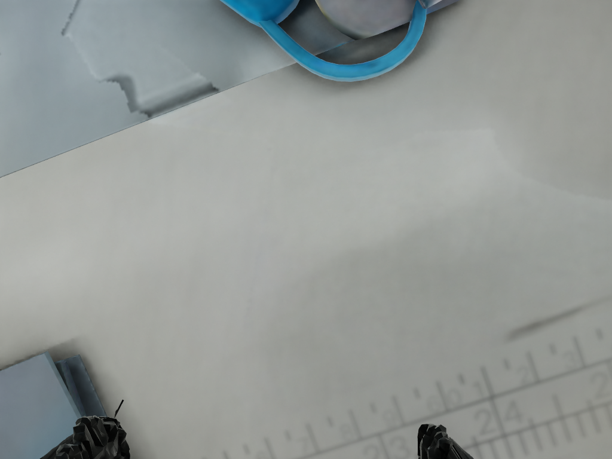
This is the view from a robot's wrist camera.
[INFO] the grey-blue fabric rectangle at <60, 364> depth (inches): 5.7
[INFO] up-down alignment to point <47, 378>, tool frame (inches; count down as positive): 0.8
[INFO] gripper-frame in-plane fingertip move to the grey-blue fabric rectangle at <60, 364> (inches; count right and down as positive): (-1.9, 0.7)
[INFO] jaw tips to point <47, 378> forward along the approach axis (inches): 1.6
